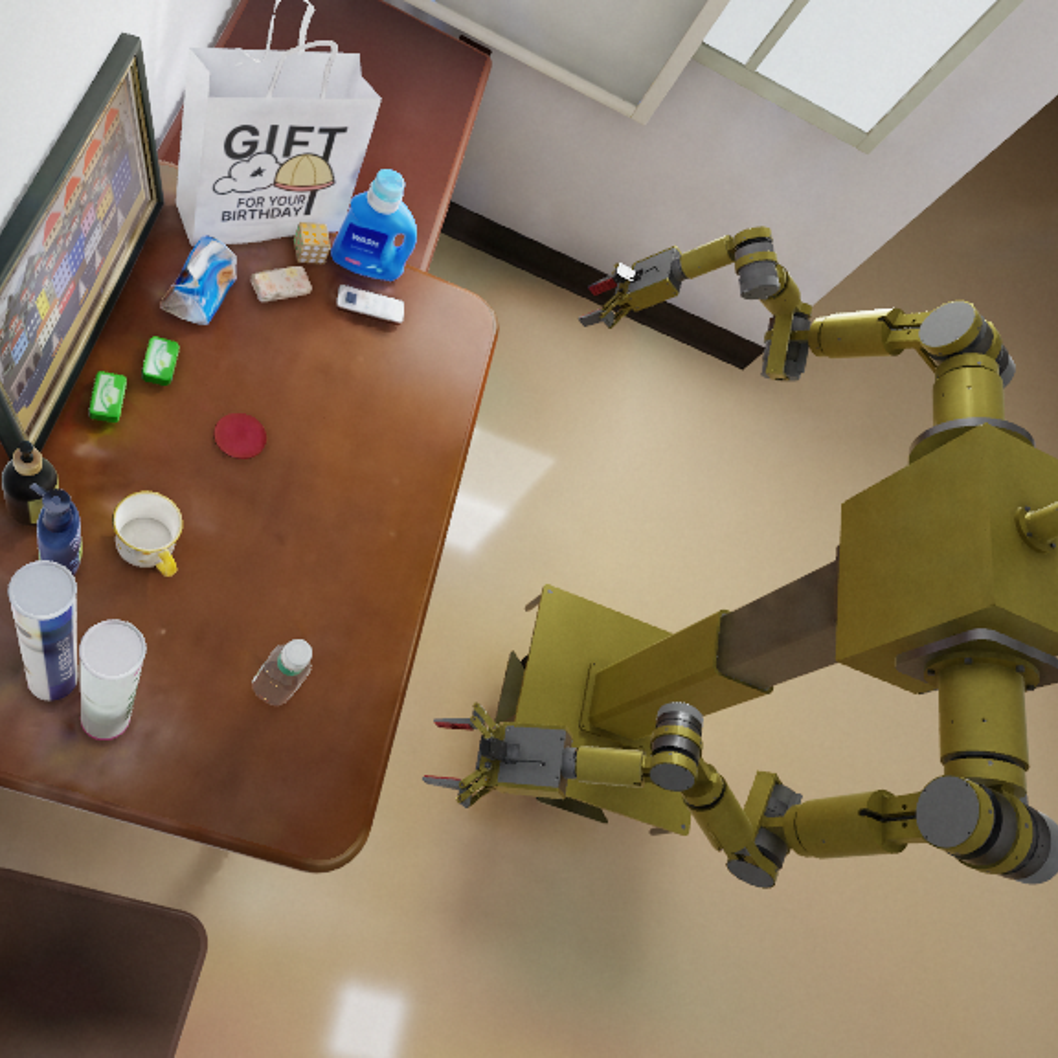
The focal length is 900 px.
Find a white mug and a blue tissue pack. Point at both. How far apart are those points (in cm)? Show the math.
White mug: pixel (155, 529), depth ≈ 148.4 cm
Blue tissue pack: pixel (197, 292), depth ≈ 160.9 cm
Gap in the image plane ≈ 42.5 cm
Depth gap = 160.9 - 148.4 = 12.5 cm
Distance = √(gap in the image plane² + depth gap²) = √(42.5² + 12.5²) = 44.3 cm
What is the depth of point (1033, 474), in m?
1.291
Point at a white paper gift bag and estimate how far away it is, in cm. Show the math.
Position in the image: (283, 146)
Edge pixels: (182, 117), (370, 133)
Size in pixels = √((370 - 182)² + (133 - 117)²) = 189 px
True size ≈ 32.7 cm
Distance from the camera = focal length × true size / size in pixels = 900 × 32.7 / 189 = 155.7 cm
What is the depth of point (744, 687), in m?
1.770
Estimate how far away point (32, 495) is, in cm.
132.6
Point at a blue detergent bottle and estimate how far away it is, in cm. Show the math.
Position in the image: (362, 254)
Edge pixels: (343, 221), (413, 250)
Size in pixels = √((413 - 343)² + (250 - 221)²) = 76 px
True size ≈ 14.5 cm
Distance from the camera = focal length × true size / size in pixels = 900 × 14.5 / 76 = 171.7 cm
